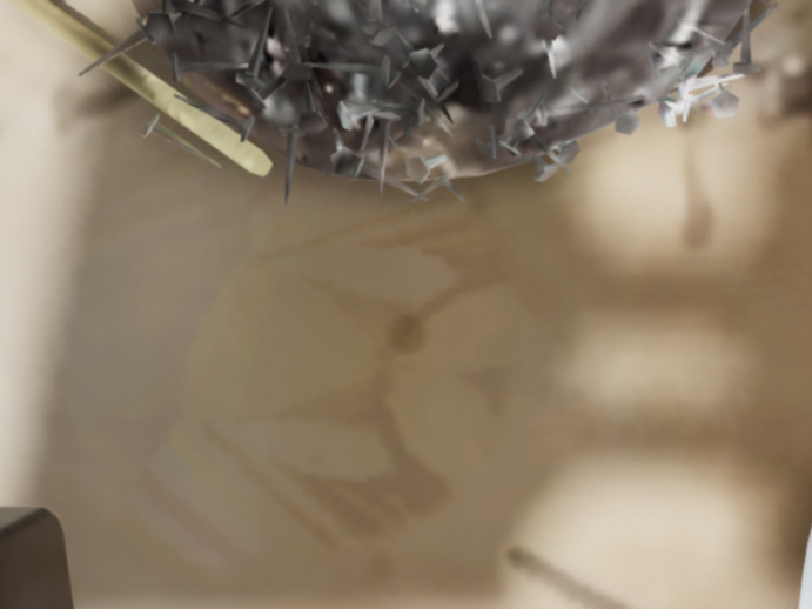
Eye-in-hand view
what's the forward distance to the spot at (223, 61) from the fingertips along the gripper's axis
A rough figure will do. Reply in plain English. That'd be 6 centimetres.
Which way to the spot at (223, 61) from the tool tip, left or right? Reply in plain English. Left, judging by the image.
